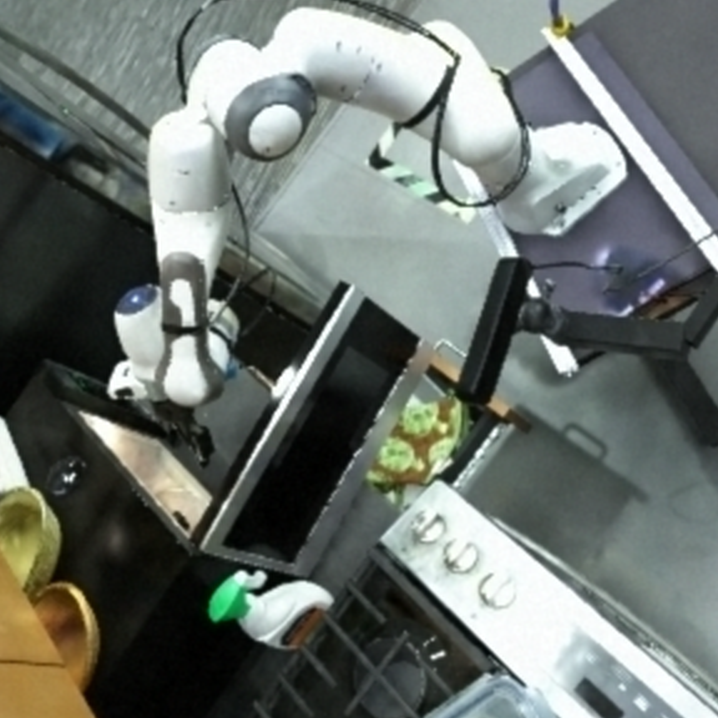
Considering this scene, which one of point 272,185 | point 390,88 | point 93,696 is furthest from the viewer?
point 272,185

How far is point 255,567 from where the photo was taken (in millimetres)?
1417

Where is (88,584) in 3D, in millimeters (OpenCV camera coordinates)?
(-415, 341, 1357)

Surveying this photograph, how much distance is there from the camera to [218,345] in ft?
4.175

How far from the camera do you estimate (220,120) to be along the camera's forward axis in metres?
1.051

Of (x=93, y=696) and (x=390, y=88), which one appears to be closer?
(x=390, y=88)

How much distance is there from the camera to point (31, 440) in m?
1.533

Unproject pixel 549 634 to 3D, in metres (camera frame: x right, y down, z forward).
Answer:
(0.257, 0.370, 1.254)

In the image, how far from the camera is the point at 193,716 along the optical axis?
1.489m

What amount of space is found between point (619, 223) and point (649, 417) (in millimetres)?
888

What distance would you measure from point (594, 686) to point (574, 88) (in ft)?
3.183

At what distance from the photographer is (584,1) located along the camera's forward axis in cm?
268.1

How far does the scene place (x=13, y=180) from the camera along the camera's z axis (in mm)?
1441

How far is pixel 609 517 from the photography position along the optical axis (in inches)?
85.49

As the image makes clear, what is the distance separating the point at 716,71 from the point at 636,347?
0.682 metres

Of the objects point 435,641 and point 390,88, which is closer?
point 390,88

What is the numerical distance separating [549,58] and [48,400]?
1.097 m
